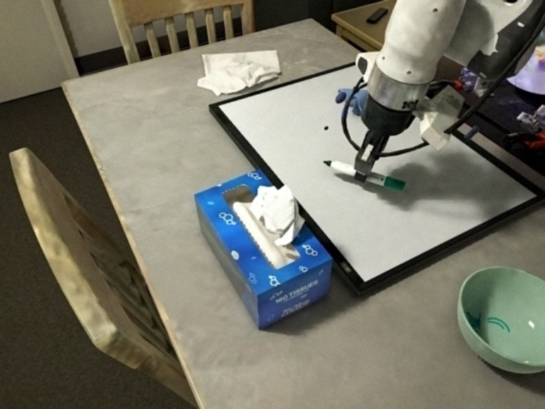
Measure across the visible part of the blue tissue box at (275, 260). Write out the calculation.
Physical size ≈ 23.7 cm
Edges: (229, 181), (303, 307)
Apparent size = √((303 − 229)² + (307 − 181)²) = 146 px
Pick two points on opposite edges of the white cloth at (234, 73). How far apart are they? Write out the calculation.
Physical size ≈ 19.2 cm
Edges: (205, 75), (280, 70)
Apparent size = √((280 − 205)² + (75 − 70)²) = 75 px
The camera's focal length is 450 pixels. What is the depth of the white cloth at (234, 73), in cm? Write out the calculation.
Distance = focal length × physical size / apparent size = 450 × 19.2 / 75 = 115.2 cm
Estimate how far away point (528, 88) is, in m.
1.019
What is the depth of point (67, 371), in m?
1.395
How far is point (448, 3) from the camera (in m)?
0.547
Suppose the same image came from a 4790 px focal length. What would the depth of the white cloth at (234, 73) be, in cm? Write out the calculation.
Distance = focal length × physical size / apparent size = 4790 × 19.2 / 75 = 1226.2 cm
